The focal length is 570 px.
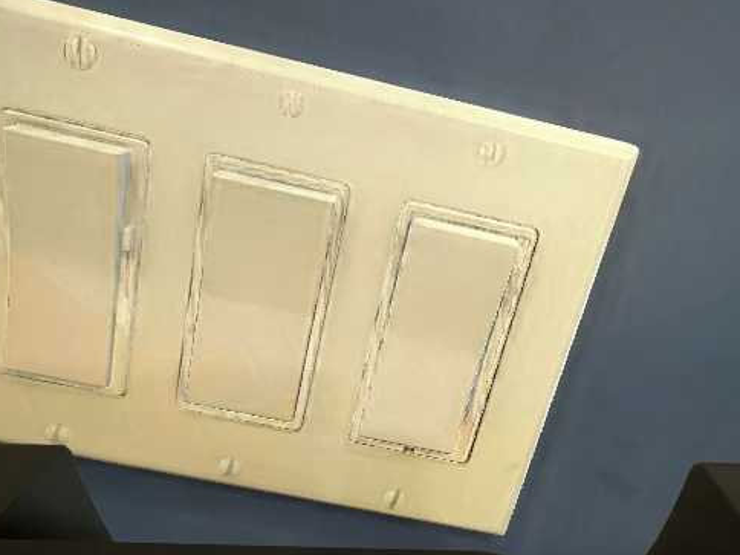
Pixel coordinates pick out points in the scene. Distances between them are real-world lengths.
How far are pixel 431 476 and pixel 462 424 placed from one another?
18 mm

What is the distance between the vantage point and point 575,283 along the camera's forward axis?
5.44 inches

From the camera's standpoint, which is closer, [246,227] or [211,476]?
[246,227]

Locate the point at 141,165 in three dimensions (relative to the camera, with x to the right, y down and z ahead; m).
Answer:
(-0.052, -0.025, 0.133)

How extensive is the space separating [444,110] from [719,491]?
99 mm

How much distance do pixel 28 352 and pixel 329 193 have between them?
0.086 m

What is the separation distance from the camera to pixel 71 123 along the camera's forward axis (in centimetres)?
13.2

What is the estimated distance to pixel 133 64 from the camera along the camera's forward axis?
0.417 ft

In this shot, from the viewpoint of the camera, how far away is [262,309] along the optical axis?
14.2 centimetres

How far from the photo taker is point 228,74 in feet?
0.416

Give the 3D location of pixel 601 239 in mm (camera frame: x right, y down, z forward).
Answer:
(56, -9, 135)

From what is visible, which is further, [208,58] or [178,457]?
[178,457]

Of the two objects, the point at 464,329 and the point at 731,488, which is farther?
the point at 464,329

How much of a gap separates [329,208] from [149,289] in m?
0.050

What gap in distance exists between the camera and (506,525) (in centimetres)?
16.3

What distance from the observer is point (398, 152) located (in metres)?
0.130

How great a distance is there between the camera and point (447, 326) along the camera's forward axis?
0.460 feet

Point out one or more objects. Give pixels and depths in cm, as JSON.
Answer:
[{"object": "light switch rocker", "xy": [246, 214], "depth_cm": 13.2}, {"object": "light switch panel", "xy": [68, 78], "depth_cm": 12.9}]
